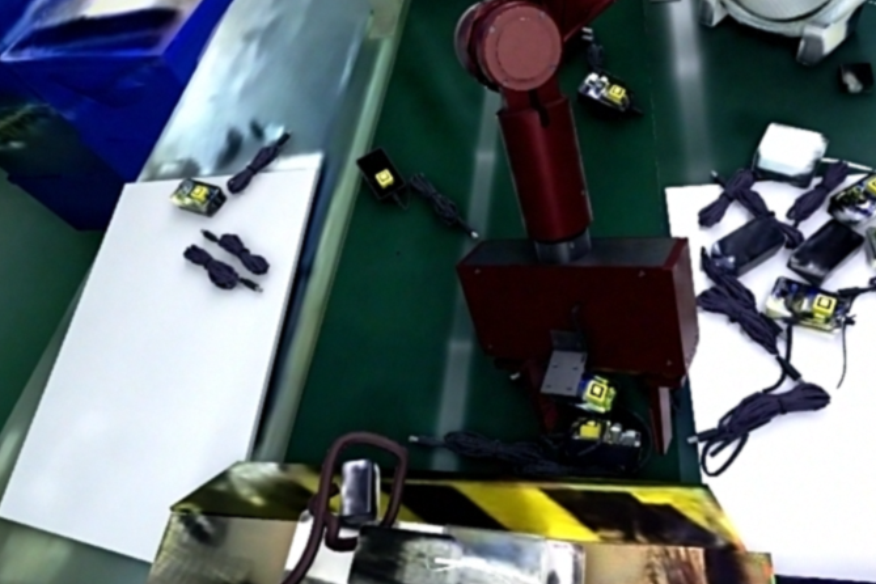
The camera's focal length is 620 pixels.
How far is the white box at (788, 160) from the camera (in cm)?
70.7
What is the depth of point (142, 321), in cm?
76.9
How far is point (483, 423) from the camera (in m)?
0.630
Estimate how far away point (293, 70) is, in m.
1.017
